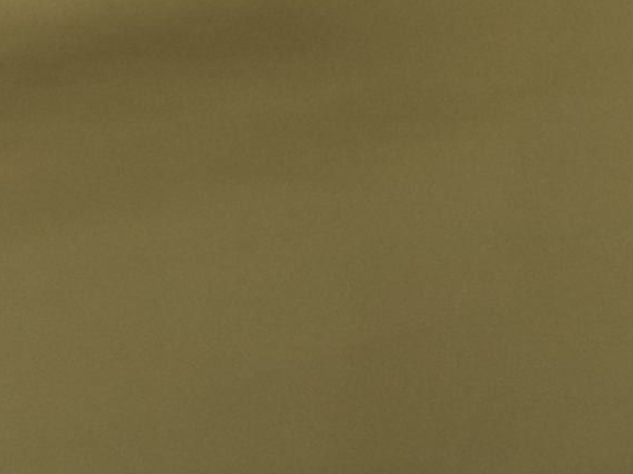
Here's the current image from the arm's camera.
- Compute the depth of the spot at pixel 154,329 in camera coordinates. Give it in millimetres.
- 53 mm
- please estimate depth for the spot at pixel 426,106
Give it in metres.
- 0.059 m
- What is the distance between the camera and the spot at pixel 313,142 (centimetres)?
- 5.8 cm
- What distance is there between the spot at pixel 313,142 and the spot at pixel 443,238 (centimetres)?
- 1.4 cm
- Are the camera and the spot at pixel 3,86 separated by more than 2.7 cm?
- yes
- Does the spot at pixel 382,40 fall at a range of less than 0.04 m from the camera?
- no
